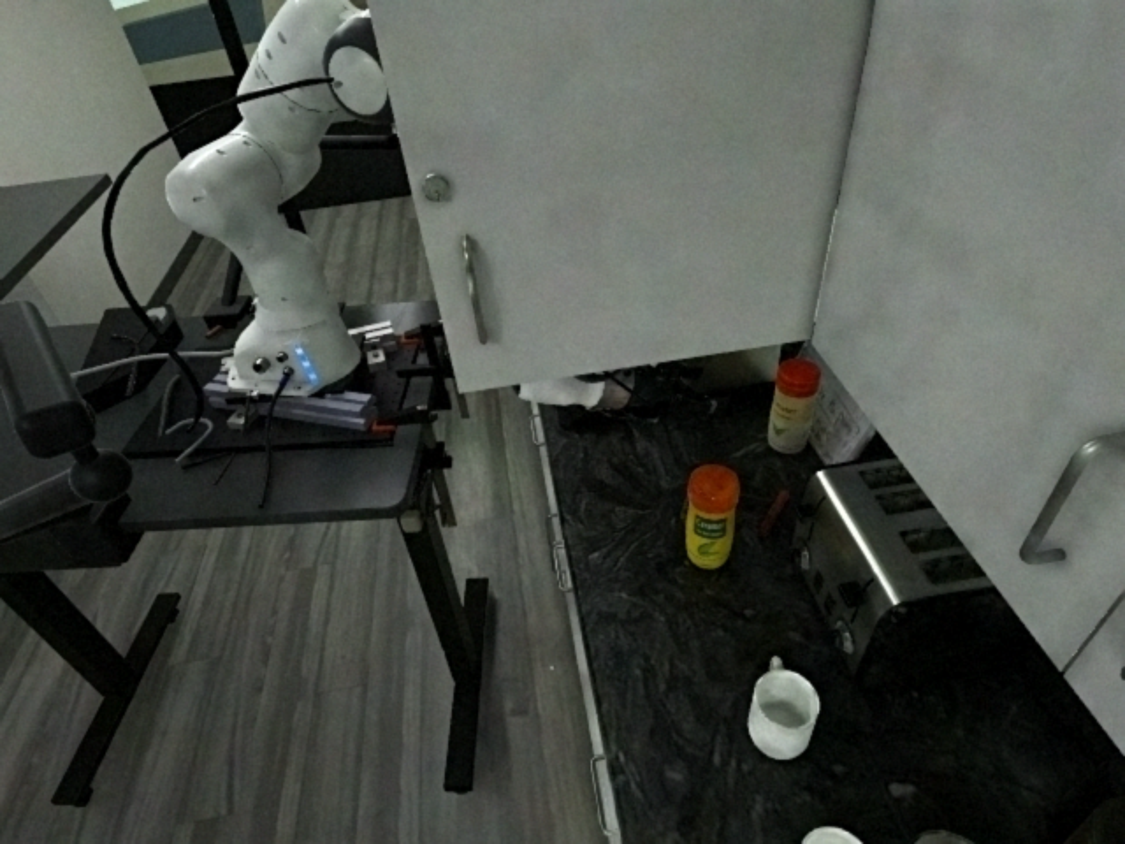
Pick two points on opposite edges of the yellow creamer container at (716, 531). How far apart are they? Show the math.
Physical size ≈ 7.1 cm
Edge pixels: (685, 533), (732, 540)
Size in the image = √((732 - 685)² + (540 - 533)²) = 48 px
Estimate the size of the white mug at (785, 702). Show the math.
Physical size ≈ 11.1 cm
Edge pixels: (768, 755), (796, 671)
Size in the image = √((796 - 768)² + (755 - 671)²) = 89 px
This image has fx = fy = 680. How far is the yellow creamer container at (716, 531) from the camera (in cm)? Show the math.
Depth = focal length × physical size / size in the image = 680 × 7.1 / 48 = 100.6 cm
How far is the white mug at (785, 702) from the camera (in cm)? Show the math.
Depth = focal length × physical size / size in the image = 680 × 11.1 / 89 = 84.8 cm
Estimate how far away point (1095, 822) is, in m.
0.598
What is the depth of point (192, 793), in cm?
174.4
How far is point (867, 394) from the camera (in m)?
0.648
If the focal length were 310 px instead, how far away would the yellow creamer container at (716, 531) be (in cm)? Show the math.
Depth = focal length × physical size / size in the image = 310 × 7.1 / 48 = 45.9 cm
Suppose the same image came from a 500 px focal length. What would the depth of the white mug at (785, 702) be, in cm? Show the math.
Depth = focal length × physical size / size in the image = 500 × 11.1 / 89 = 62.4 cm
